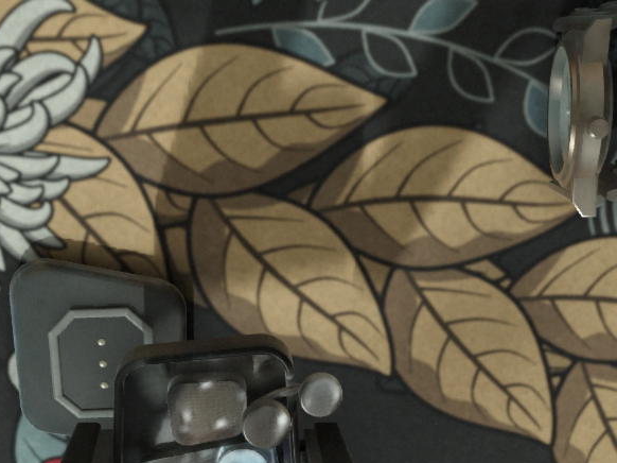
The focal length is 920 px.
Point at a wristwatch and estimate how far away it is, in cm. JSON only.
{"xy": [583, 135], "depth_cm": 16.4}
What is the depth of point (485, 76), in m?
0.191
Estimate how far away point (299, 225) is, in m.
0.201
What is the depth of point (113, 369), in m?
0.203
